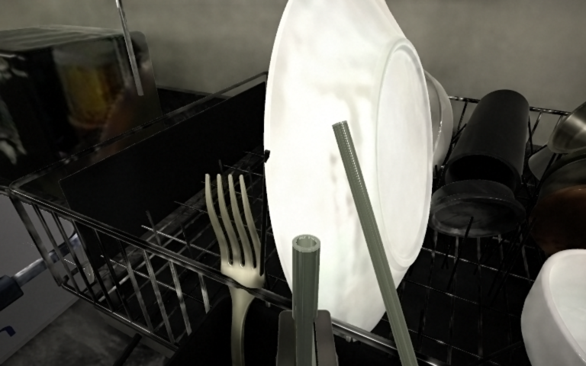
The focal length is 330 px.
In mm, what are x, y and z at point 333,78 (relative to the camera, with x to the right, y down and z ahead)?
(18, -46, 142)

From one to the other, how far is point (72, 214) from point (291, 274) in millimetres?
160

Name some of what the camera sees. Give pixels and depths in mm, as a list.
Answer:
- straw (359, 196): 129 mm
- fork (249, 278): 163 mm

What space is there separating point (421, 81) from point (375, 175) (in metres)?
0.12

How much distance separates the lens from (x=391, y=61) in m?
0.18

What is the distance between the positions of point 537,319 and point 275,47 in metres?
0.18

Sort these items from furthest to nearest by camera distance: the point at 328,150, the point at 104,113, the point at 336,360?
1. the point at 104,113
2. the point at 328,150
3. the point at 336,360

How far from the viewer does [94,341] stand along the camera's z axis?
0.31 metres

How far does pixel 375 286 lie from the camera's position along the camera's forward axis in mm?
179

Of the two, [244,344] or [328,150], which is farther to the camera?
[244,344]

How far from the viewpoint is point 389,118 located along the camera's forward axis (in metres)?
0.18

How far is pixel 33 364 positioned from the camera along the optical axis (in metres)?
0.29

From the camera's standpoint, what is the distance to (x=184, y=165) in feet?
1.31

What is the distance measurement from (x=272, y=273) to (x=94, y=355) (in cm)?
18.6

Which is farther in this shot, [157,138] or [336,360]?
[157,138]

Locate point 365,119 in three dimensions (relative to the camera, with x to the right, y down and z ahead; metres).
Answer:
(0.033, -0.029, 0.149)

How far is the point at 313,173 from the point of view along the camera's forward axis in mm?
136

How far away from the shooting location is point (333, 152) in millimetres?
140
